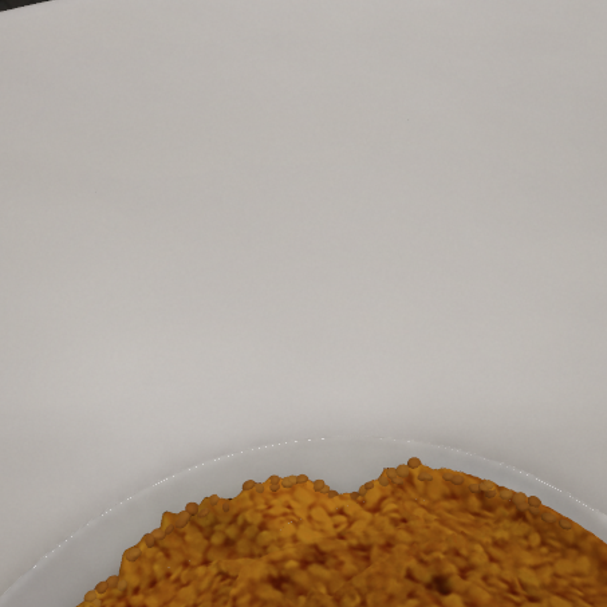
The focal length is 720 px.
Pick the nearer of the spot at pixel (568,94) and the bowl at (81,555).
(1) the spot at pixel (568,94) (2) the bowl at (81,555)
2
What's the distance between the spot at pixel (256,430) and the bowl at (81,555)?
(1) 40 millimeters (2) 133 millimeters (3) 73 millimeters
3
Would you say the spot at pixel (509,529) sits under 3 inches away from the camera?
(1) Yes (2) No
2
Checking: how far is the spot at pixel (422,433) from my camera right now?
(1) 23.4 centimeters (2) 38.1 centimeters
1
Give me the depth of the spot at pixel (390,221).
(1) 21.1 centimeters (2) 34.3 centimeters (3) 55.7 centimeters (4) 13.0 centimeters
2
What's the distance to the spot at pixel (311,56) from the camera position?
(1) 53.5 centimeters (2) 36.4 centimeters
1
